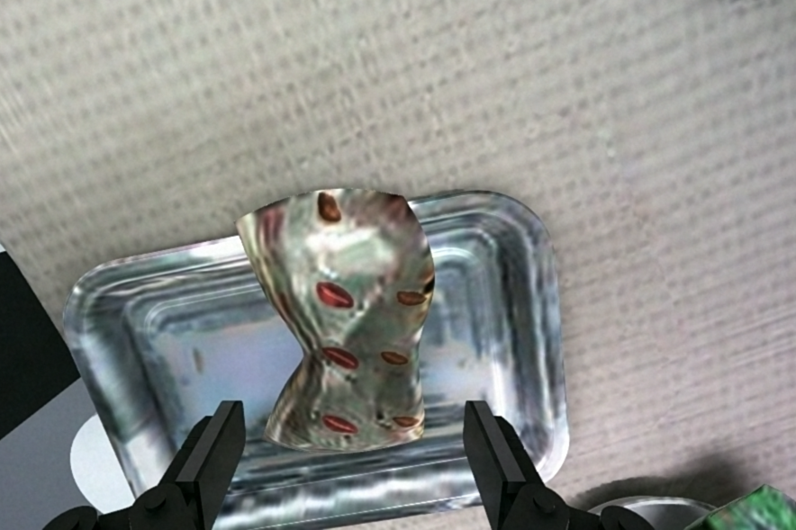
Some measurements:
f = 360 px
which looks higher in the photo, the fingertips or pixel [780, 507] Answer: The fingertips are higher in the photo.
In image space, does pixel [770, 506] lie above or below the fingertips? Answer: Pixel [770, 506] appears below the fingertips in the image.
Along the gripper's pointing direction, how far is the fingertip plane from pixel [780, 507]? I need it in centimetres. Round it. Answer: 3 centimetres more.
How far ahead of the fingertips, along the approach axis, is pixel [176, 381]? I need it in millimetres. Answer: Around 71 millimetres forward.
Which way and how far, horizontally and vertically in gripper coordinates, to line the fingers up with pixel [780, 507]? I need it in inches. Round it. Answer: Aligning the claw with pixel [780, 507] in gripper coordinates takes 9 inches right and 4 inches down.
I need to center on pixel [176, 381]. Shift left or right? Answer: Easy: left.
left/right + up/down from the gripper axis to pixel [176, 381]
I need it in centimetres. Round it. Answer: It's 11 centimetres left and 4 centimetres down in the gripper's frame.
